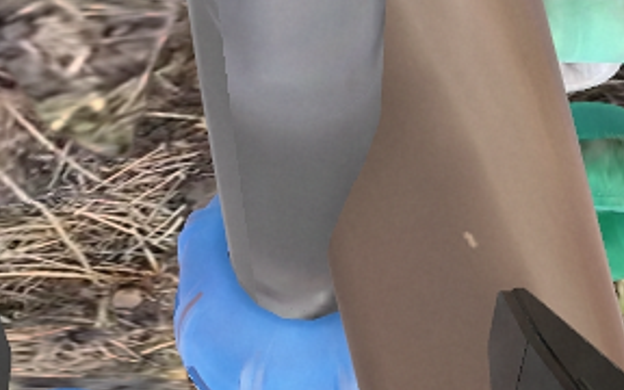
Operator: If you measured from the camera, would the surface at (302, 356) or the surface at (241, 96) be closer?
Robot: The surface at (241, 96)
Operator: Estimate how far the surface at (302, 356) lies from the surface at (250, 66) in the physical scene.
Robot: 8.3 centimetres
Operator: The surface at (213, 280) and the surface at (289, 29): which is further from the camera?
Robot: The surface at (213, 280)
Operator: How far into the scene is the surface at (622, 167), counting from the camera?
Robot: 46.9 centimetres
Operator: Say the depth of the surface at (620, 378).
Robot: 11.4 centimetres
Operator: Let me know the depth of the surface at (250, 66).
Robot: 19.1 centimetres
